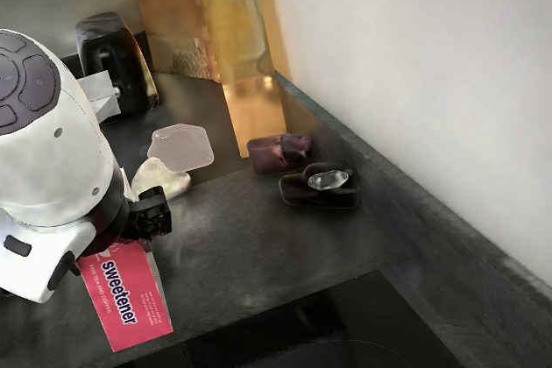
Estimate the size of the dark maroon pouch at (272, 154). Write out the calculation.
Actual size ≈ 10.2 cm
Edges: (249, 158), (313, 149)
Size in pixels = sqrt((313 - 249)^2 + (158 - 149)^2) = 65 px
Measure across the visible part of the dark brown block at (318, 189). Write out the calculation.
Actual size ≈ 6.3 cm
Edges: (318, 162), (318, 207)
Size in pixels = 207 - 162 = 45 px
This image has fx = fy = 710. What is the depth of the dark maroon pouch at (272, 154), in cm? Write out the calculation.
Distance = focal length * actual size / size in pixels = 710 * 10.2 / 65 = 111.4 cm
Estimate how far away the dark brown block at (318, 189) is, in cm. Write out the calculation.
Distance = focal length * actual size / size in pixels = 710 * 6.3 / 45 = 99.4 cm
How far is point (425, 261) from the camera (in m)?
0.807
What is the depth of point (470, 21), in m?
0.588
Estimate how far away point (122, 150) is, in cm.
139.3
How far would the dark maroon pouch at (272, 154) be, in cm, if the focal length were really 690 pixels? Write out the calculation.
Distance = focal length * actual size / size in pixels = 690 * 10.2 / 65 = 108.3 cm
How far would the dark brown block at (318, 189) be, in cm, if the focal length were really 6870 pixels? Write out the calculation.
Distance = focal length * actual size / size in pixels = 6870 * 6.3 / 45 = 961.8 cm
